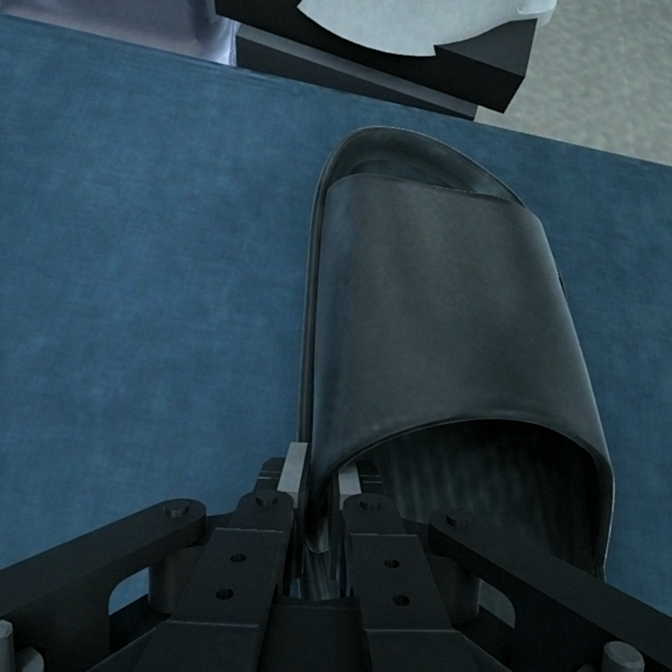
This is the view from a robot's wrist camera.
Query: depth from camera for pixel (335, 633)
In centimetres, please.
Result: ~7.4 cm.
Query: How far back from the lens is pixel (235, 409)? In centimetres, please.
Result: ~20.5 cm.
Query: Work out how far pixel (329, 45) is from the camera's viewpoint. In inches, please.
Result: ~11.0 in.
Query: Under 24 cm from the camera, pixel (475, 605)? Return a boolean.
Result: True
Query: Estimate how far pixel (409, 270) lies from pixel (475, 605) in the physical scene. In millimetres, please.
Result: ~88 mm.
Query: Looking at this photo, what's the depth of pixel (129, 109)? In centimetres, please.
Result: ~24.9 cm.
